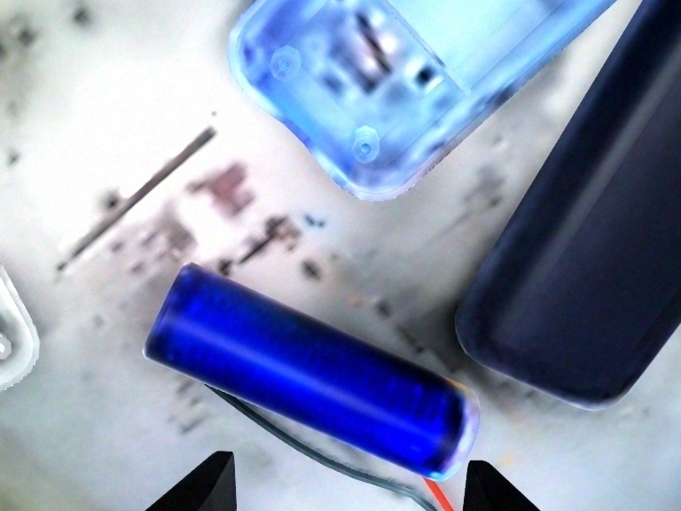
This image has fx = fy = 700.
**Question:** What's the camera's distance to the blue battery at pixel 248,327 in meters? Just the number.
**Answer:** 0.138

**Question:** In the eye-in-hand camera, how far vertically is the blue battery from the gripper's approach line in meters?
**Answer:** up by 0.012

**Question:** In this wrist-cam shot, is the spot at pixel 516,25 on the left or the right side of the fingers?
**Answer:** right

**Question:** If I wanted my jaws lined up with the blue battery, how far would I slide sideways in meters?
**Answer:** left by 0.020

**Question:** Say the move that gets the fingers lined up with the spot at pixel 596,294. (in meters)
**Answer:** right by 0.049, then up by 0.017

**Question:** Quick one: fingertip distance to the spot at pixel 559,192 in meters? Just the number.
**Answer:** 0.067

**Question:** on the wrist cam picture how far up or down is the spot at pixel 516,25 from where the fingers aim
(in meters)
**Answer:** up by 0.067

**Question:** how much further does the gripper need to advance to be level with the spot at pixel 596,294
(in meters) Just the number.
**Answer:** 0.037

